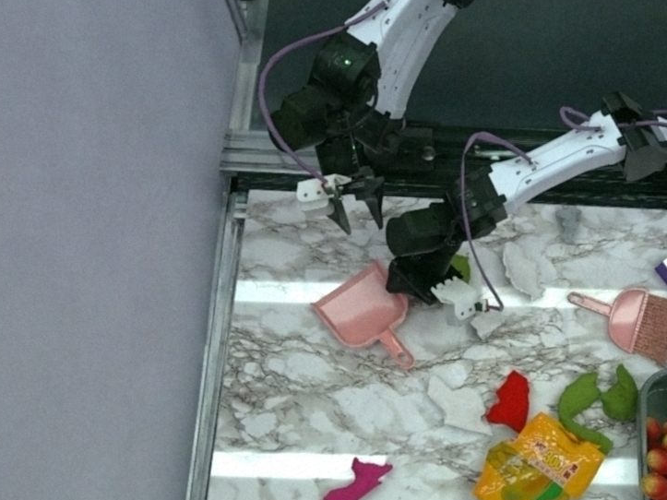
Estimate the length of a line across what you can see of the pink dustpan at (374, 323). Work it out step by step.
True size ≈ 13.1 cm
Edges: (346, 345), (407, 299)
Size in pixels = √((407 - 346)² + (345 - 299)²) = 76 px
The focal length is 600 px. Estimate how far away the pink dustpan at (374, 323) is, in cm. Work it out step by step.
Depth = focal length · true size / size in pixels = 600 · 13.1 / 76 = 103.4 cm
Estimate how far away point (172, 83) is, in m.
0.90
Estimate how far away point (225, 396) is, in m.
1.01
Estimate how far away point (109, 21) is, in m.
0.71
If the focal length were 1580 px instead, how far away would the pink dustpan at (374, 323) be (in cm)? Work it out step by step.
Depth = focal length · true size / size in pixels = 1580 · 13.1 / 76 = 272.3 cm
